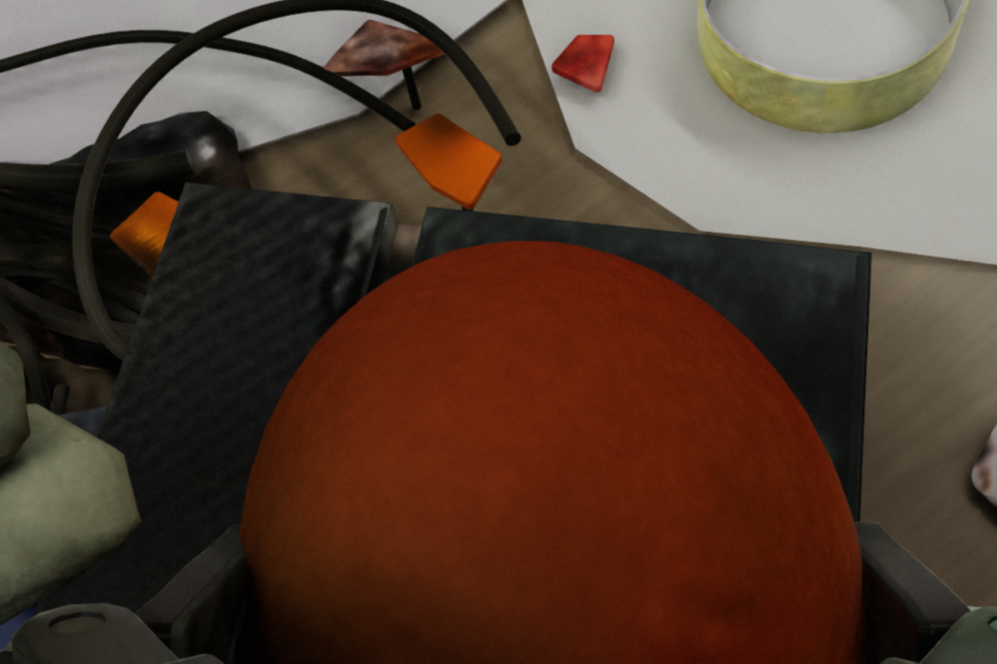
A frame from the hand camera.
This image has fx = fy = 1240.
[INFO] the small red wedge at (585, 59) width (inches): 0.6
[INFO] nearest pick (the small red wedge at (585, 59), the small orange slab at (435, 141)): small orange slab
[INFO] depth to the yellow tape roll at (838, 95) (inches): 14.3
